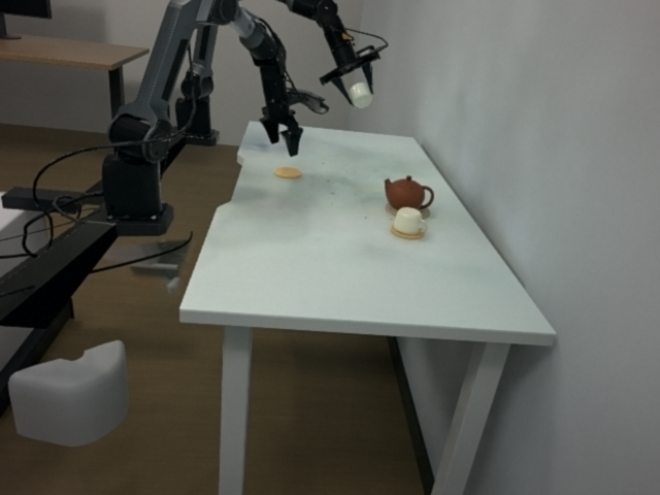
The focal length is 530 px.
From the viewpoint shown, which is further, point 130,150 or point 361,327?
point 130,150

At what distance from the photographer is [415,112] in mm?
1942

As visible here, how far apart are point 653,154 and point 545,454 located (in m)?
0.497

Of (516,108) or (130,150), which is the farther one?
(516,108)

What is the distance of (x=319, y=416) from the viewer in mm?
1653

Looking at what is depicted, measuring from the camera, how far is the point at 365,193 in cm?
132.2

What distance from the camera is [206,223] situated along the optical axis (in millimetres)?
2831

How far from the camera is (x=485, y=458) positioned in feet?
3.571

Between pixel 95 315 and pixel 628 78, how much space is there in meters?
1.875

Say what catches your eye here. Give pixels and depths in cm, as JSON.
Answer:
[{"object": "brown teapot", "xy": [395, 193], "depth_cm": 119.4}]

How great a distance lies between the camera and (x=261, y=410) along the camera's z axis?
1.645 m

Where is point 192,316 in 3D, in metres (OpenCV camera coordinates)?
(-0.206, 0.102, 0.790)

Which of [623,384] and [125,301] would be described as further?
[125,301]

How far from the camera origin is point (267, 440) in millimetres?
1541

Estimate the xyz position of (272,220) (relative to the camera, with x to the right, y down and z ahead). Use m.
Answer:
(-0.120, -0.057, 1.110)

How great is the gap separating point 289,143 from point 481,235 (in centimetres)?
49.7

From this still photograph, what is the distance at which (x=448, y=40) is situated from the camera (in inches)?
62.72

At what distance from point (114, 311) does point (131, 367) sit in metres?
0.349
